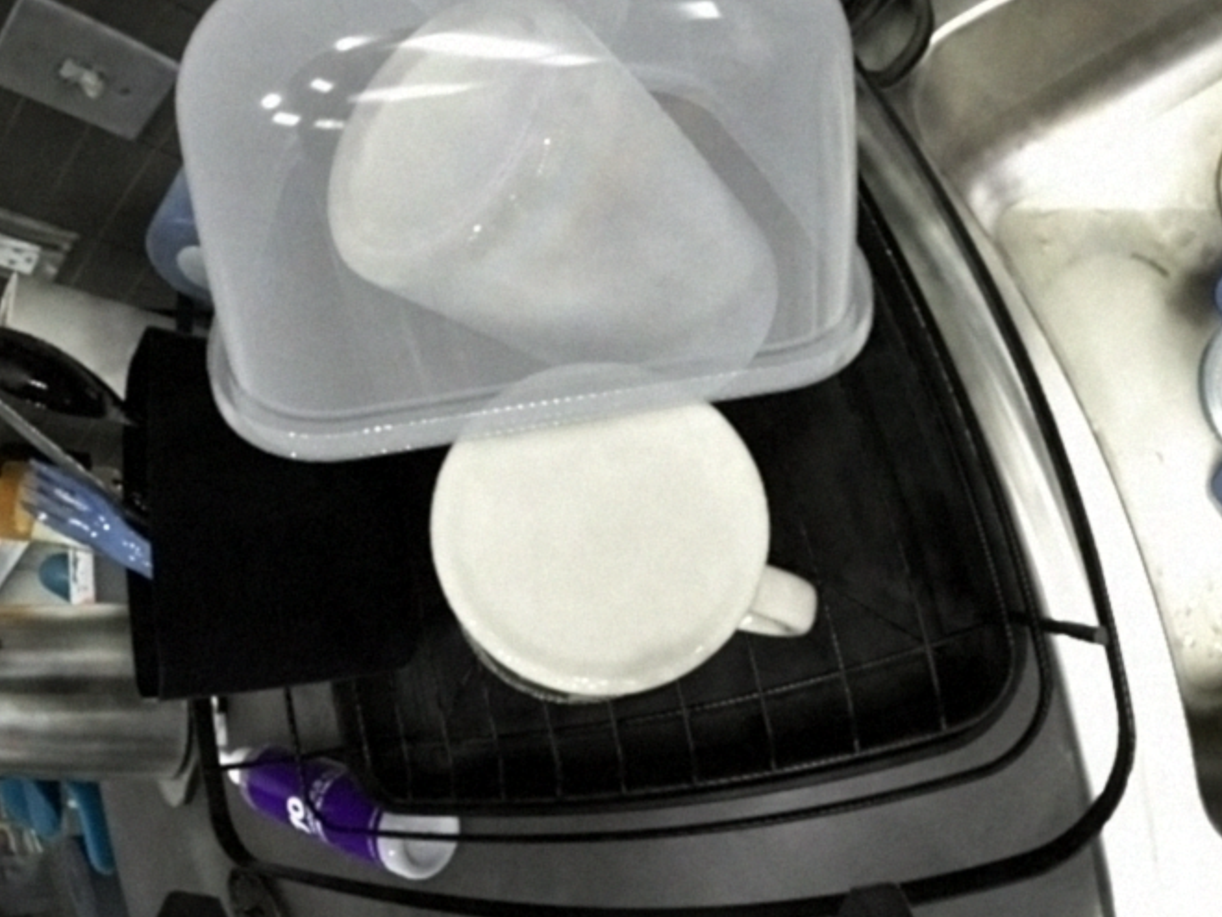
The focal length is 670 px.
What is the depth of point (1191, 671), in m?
0.199
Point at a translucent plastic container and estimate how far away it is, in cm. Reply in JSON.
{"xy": [541, 75], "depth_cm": 9.7}
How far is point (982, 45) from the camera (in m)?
0.230
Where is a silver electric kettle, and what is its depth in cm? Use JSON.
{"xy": [86, 723], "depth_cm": 37.5}
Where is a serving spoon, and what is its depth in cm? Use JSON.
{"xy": [37, 371], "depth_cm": 23.4}
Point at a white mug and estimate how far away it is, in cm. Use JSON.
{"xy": [663, 499], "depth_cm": 14.1}
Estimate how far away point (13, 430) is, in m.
0.573
